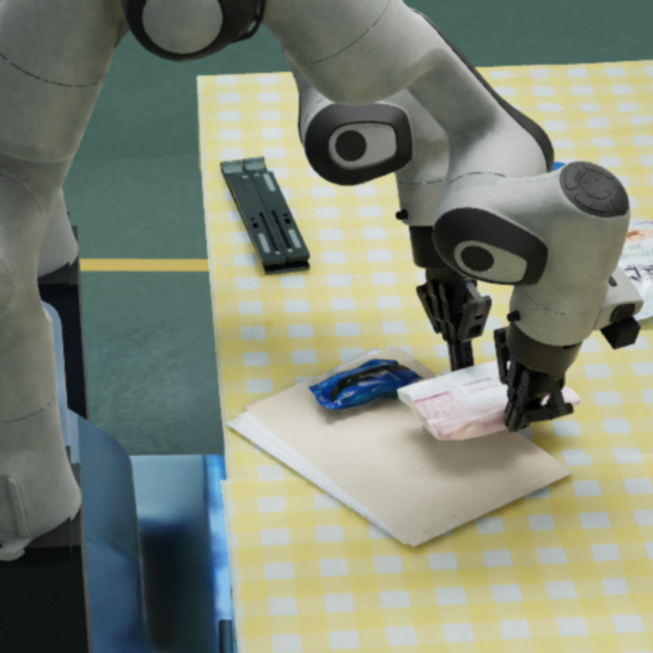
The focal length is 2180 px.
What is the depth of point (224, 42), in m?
1.842
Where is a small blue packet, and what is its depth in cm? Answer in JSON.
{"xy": [341, 391], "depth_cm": 236.0}
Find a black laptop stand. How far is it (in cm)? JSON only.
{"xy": [274, 243], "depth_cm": 265.0}
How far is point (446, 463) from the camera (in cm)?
229.4
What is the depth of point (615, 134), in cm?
291.8
